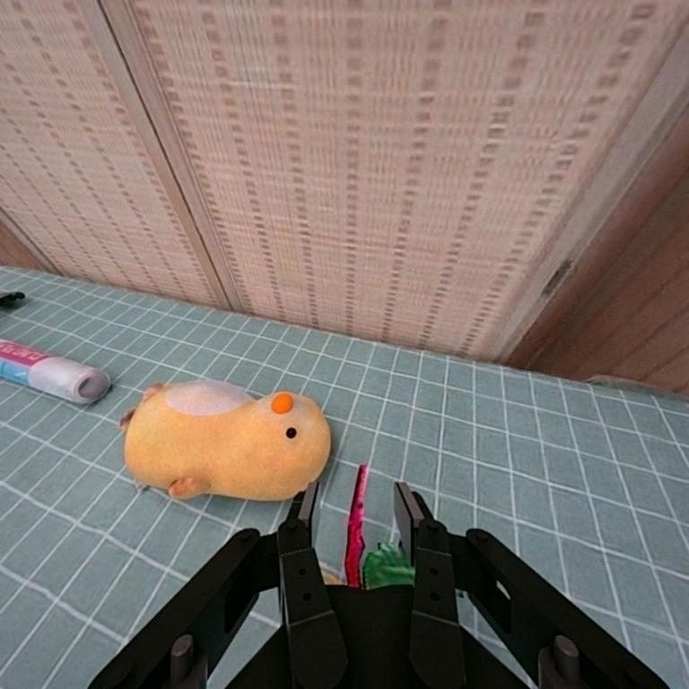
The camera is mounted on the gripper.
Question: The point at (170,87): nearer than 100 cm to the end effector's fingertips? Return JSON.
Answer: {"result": true}

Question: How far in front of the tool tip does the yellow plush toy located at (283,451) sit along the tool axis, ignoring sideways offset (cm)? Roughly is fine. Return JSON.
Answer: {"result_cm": 7}

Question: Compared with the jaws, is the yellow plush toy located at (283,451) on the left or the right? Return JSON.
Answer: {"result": "left"}

